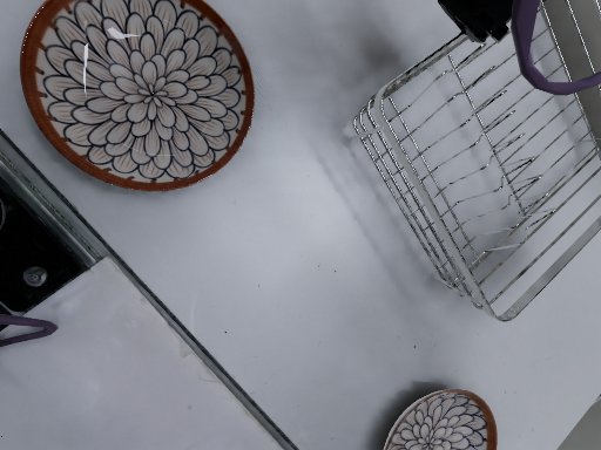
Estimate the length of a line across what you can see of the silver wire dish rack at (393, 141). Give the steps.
True span ≈ 31.7 cm
Opposite edges: (417, 63), (563, 268)
Span in pixels = √((563 − 417)² + (268 − 63)²) = 252 px
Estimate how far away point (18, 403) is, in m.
0.323
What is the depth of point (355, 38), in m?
0.415
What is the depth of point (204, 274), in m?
0.377
